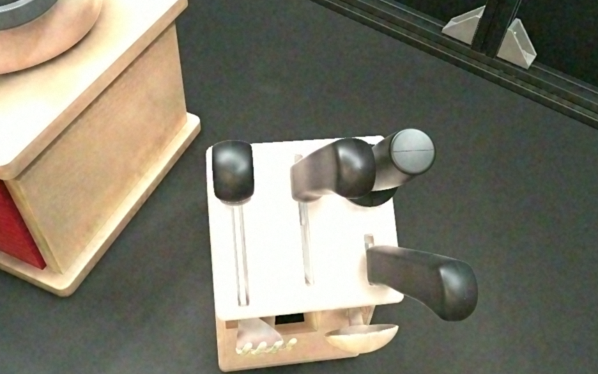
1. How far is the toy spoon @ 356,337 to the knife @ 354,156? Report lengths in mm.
80 millimetres.
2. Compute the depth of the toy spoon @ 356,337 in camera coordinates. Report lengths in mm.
216 millimetres.
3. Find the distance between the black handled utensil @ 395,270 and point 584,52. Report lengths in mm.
322 millimetres.
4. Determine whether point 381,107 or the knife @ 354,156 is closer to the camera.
The knife @ 354,156.
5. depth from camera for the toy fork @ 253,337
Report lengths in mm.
243 millimetres.
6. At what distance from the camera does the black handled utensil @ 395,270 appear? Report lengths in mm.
195 millimetres.
